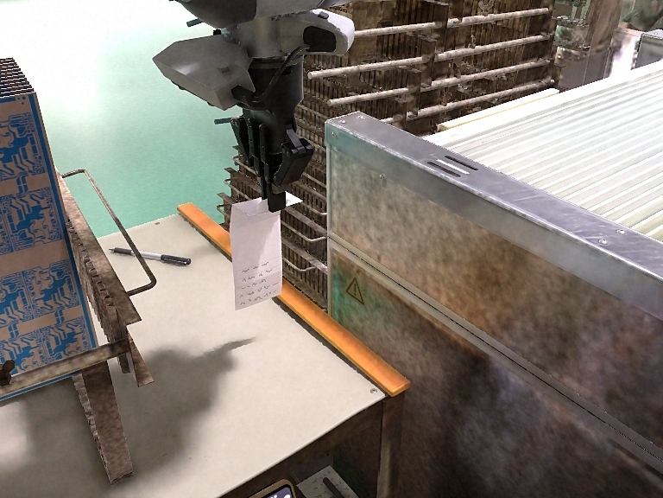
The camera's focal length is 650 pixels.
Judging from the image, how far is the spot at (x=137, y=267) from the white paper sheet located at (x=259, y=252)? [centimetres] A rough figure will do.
34 centimetres
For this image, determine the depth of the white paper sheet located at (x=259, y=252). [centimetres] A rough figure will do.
83 centimetres
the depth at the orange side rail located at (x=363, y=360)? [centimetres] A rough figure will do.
85 centimetres
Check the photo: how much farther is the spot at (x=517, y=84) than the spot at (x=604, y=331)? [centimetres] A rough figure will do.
66 centimetres
